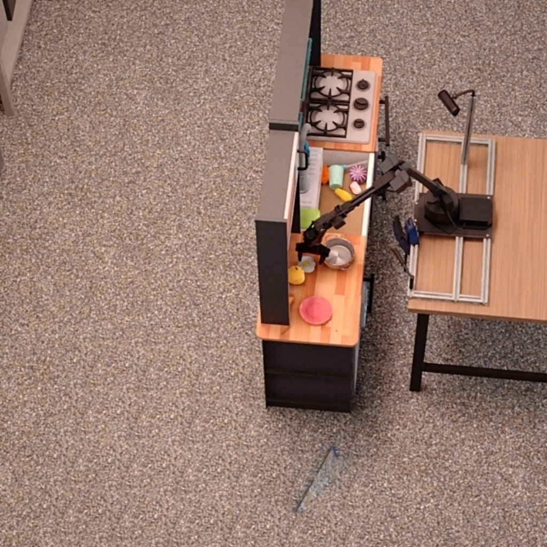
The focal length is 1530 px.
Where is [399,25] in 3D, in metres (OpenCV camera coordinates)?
(0.473, -0.931, 5.754)

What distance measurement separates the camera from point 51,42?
5.748 m

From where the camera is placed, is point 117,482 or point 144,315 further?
point 144,315

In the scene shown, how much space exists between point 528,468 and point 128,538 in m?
1.249

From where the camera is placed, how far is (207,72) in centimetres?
564.9

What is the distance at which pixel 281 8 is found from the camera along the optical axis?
228.93 inches

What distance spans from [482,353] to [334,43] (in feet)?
4.659

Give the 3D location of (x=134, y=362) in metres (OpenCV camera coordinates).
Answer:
(-0.451, 0.291, 4.980)

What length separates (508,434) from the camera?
4.808 meters

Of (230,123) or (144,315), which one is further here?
(230,123)

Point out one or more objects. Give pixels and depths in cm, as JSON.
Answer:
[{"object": "mint green cup", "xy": [337, 180], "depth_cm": 476.7}, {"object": "pink plate", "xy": [319, 307], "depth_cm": 445.1}, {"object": "silver metal pot", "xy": [341, 247], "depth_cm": 456.7}, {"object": "microwave door", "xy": [293, 171], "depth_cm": 412.2}]

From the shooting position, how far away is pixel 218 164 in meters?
5.416

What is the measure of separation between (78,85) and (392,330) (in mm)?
1539

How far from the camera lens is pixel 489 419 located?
4.839 metres

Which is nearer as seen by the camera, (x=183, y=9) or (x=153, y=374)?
(x=153, y=374)

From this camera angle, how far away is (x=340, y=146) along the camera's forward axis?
4780 millimetres

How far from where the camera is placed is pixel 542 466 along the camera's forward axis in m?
4.745

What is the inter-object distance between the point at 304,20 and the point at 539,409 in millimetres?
1463
